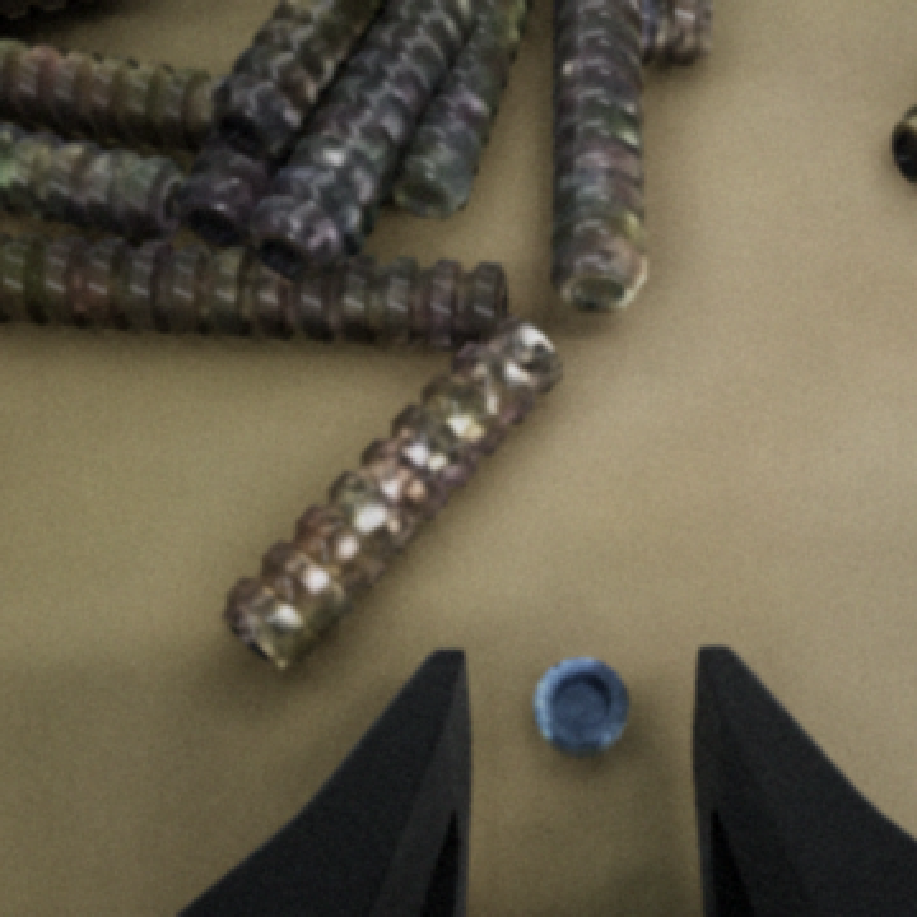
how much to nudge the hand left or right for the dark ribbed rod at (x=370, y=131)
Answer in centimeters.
2.5 left

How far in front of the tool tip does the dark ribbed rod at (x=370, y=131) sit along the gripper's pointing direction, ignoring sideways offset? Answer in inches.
2.5

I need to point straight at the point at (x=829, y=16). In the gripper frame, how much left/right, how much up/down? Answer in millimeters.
40 right / 40 up

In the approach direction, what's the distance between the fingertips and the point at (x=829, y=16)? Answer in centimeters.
10.7

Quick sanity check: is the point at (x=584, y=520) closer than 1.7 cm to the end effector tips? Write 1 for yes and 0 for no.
0

